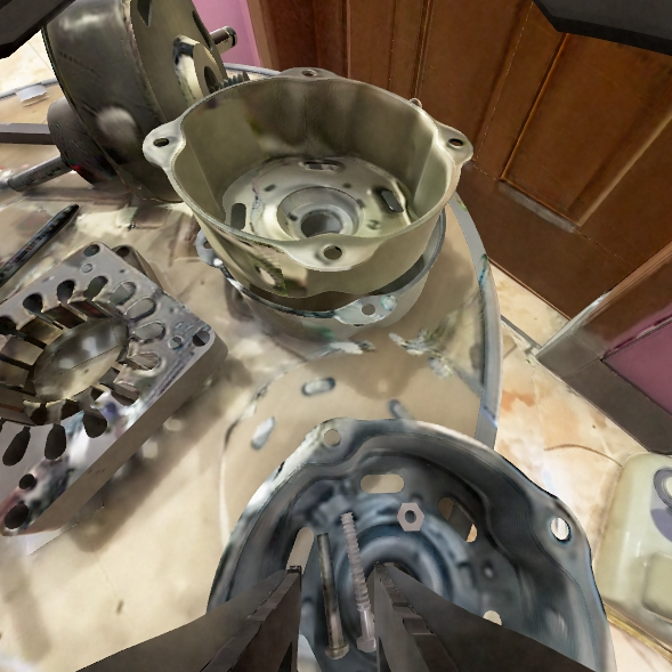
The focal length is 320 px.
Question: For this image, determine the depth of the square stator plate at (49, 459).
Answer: 0.094 metres

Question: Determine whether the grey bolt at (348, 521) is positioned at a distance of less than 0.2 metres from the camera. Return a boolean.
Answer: true

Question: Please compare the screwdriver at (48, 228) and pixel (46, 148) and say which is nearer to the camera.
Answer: the screwdriver at (48, 228)

